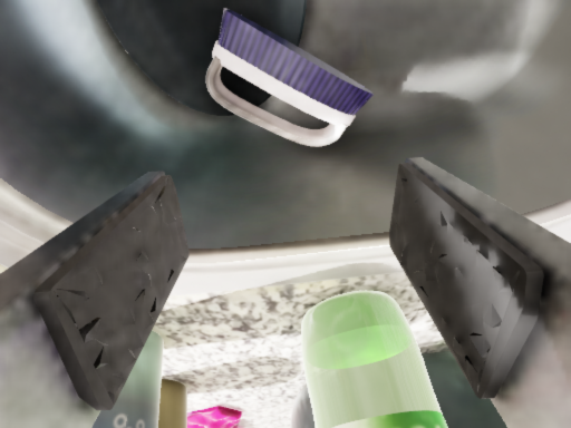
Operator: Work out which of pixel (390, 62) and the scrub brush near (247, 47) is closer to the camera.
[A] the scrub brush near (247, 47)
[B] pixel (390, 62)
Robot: [A] the scrub brush near (247, 47)
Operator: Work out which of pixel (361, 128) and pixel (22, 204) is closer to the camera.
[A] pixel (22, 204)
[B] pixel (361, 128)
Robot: [A] pixel (22, 204)
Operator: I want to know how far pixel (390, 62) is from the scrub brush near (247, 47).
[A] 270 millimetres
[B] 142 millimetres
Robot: [B] 142 millimetres
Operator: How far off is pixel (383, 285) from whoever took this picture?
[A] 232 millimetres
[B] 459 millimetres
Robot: [A] 232 millimetres
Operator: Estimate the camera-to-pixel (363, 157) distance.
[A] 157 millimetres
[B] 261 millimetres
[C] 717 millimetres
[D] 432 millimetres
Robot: [B] 261 millimetres
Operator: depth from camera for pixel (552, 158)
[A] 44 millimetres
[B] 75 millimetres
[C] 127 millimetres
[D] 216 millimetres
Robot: [D] 216 millimetres
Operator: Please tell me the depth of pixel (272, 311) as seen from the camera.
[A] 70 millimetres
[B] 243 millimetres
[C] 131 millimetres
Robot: [B] 243 millimetres
